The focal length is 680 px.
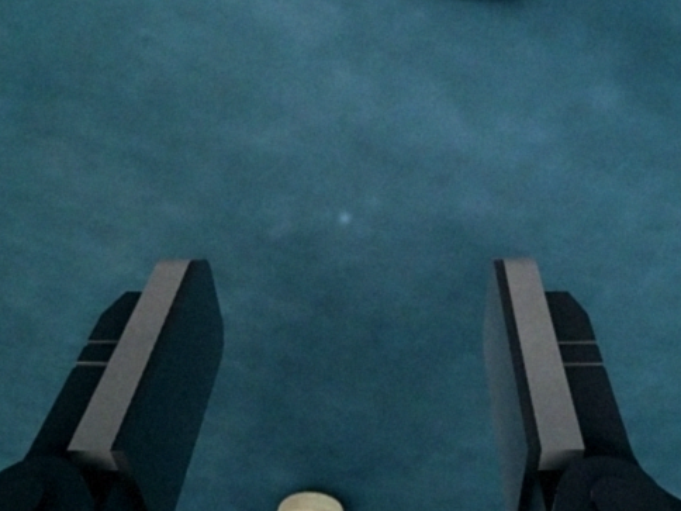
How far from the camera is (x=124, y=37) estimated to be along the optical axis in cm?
15.9

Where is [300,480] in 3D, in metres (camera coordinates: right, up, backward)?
(-0.015, -0.087, -0.273)

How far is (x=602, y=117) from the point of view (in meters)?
0.161

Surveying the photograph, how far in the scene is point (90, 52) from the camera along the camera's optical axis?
16.2 cm

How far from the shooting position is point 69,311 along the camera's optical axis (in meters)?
0.220

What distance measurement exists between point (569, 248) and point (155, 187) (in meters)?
0.116

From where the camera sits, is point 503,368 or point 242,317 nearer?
point 503,368

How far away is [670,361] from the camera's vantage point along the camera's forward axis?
8.46 inches

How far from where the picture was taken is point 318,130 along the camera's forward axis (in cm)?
17.1

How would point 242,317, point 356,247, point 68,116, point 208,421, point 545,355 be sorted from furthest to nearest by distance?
1. point 208,421
2. point 242,317
3. point 356,247
4. point 68,116
5. point 545,355

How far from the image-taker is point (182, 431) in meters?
0.103

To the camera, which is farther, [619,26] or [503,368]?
[619,26]

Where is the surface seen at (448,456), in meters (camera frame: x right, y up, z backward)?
(0.041, -0.075, -0.257)

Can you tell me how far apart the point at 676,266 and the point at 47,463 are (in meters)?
0.171

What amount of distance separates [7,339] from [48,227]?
53 mm

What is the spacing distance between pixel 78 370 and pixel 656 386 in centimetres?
19.2

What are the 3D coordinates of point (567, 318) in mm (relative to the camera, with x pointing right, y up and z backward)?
(34, -9, -99)

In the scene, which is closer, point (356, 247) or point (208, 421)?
point (356, 247)

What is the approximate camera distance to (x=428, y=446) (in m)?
0.254

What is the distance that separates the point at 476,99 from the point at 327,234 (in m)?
0.058

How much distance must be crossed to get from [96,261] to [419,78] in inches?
4.33

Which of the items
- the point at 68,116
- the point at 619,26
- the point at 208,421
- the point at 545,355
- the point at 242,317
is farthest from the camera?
the point at 208,421

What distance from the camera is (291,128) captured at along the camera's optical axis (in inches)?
6.73
